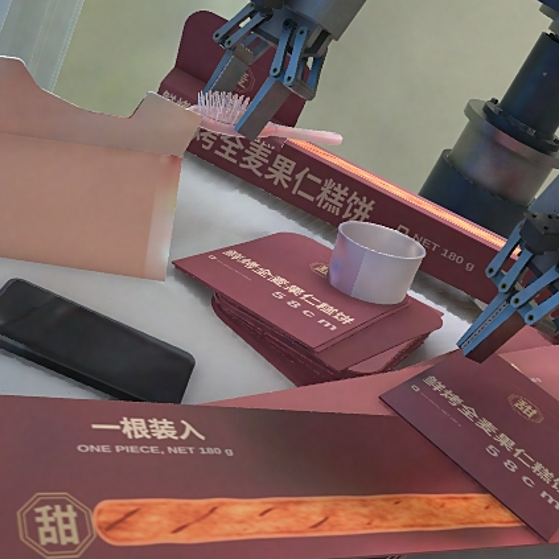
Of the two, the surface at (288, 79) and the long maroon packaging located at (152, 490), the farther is the surface at (288, 79).
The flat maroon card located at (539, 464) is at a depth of 0.63 metres.
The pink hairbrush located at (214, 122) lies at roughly 0.70 metres from the camera.
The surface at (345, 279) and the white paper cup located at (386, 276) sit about 0.04 metres from each other.
